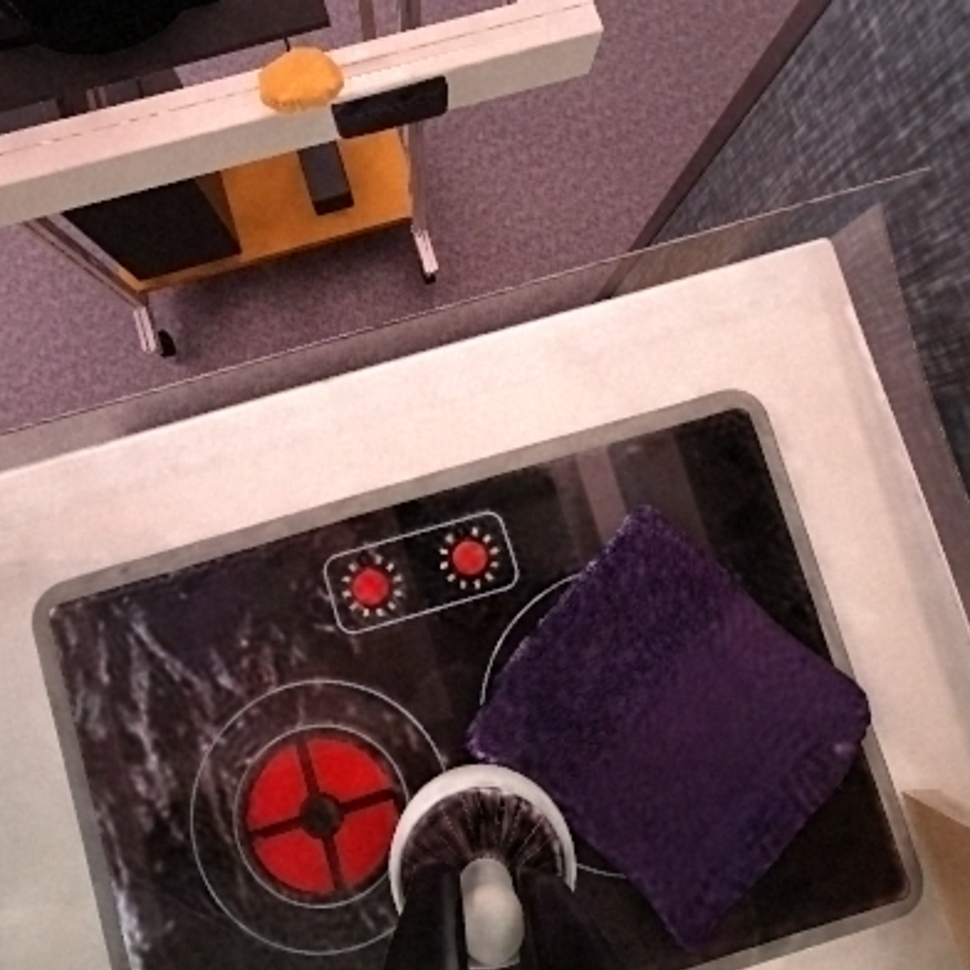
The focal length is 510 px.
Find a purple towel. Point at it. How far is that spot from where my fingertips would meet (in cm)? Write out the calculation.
Where the fingertips would meet: at (487, 915), depth ≈ 11.8 cm
Purple towel: at (713, 706), depth ≈ 17.5 cm
Forward = object depth - fingertip depth = 17.5 - 11.8 = 5.7 cm
Right of the fingertips ≈ 8.2 cm
Down from the fingertips ≈ -2.4 cm
Total distance = √(forward² + right² + down²) = √(5.7² + 8.2² + (-2.4)²) = 10.3 cm
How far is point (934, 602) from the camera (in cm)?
19.1
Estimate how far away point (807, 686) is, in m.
0.17
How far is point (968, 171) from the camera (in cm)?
21.8
